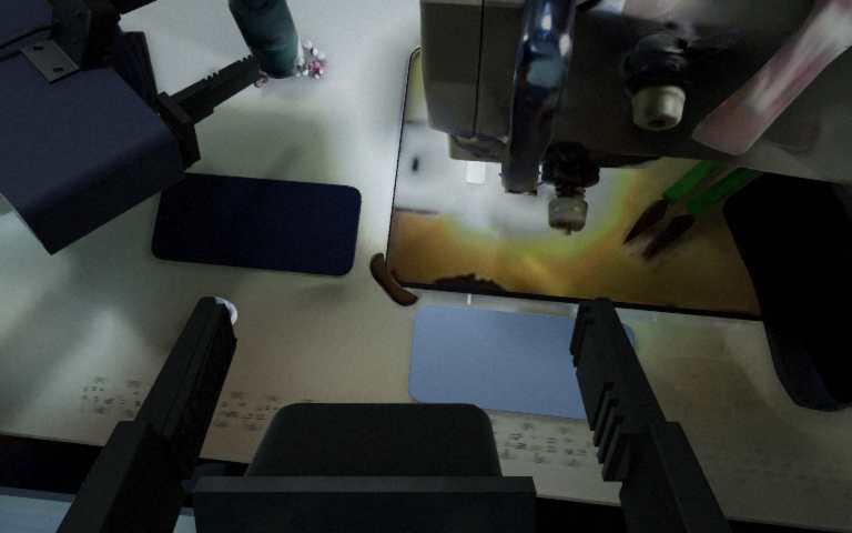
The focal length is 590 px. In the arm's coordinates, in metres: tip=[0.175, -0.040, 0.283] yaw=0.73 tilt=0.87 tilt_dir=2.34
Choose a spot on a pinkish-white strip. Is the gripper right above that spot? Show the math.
Pinkish-white strip: pixel (726, 134)
Going straight down, the gripper lands at: (440, 360)
Offset right in the image ≈ 0.107 m
Offset up in the image ≈ 0.070 m
Image right, in the arm's axes = (cos(yaw), sin(yaw)) = (cos(0.73), sin(0.73)) = (0.745, 0.667)
Image up, in the arm's axes = (-sin(yaw), cos(yaw)) = (-0.667, 0.745)
Move = offset right × image right + offset up × image up = 0.107 × (0.745, 0.667) + 0.070 × (-0.667, 0.745) = (0.033, 0.124) m
Goal = tip + move = (0.175, -0.040) + (0.033, 0.124) = (0.208, 0.084) m
Length of the move = √(0.033² + 0.124²) = 0.128 m
Lined up (within 0.02 m)? 0.128 ≥ 0.02, so no
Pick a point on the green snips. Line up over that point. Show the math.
Green snips: pixel (726, 183)
Going straight down, the gripper lands at: (440, 360)
Offset right in the image ≈ 0.200 m
Offset up in the image ≈ 0.120 m
Image right, in the arm's axes = (cos(yaw), sin(yaw)) = (cos(0.73), sin(0.73)) = (0.745, 0.667)
Image up, in the arm's axes = (-sin(yaw), cos(yaw)) = (-0.667, 0.745)
Move = offset right × image right + offset up × image up = 0.200 × (0.745, 0.667) + 0.120 × (-0.667, 0.745) = (0.069, 0.223) m
Goal = tip + move = (0.175, -0.040) + (0.069, 0.223) = (0.244, 0.183) m
Length of the move = √(0.069² + 0.223²) = 0.233 m
Lined up to begin with (within 0.02 m)? 0.233 ≥ 0.02, so no
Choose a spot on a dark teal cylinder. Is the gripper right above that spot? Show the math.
Dark teal cylinder: pixel (277, 29)
Going straight down, the gripper lands at: (440, 360)
Offset right in the image ≈ -0.106 m
Offset up in the image ≈ 0.220 m
Image right, in the arm's axes = (cos(yaw), sin(yaw)) = (cos(0.73), sin(0.73)) = (0.745, 0.667)
Image up, in the arm's axes = (-sin(yaw), cos(yaw)) = (-0.667, 0.745)
Move = offset right × image right + offset up × image up = -0.106 × (0.745, 0.667) + 0.220 × (-0.667, 0.745) = (-0.226, 0.093) m
Goal = tip + move = (0.175, -0.040) + (-0.226, 0.093) = (-0.051, 0.053) m
Length of the move = √((-0.226)² + 0.093²) = 0.244 m
Lined up (within 0.02 m)? 0.244 ≥ 0.02, so no
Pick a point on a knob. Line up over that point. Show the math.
Knob: pixel (566, 218)
Going straight down, the gripper lands at: (440, 360)
Offset right in the image ≈ 0.065 m
Offset up in the image ≈ 0.062 m
Image right, in the arm's axes = (cos(yaw), sin(yaw)) = (cos(0.73), sin(0.73)) = (0.745, 0.667)
Image up, in the arm's axes = (-sin(yaw), cos(yaw)) = (-0.667, 0.745)
Move = offset right × image right + offset up × image up = 0.065 × (0.745, 0.667) + 0.062 × (-0.667, 0.745) = (0.007, 0.090) m
Goal = tip + move = (0.175, -0.040) + (0.007, 0.090) = (0.182, 0.050) m
Length of the move = √(0.007² + 0.090²) = 0.090 m
Lined up to begin with (within 0.02 m)? 0.090 ≥ 0.02, so no
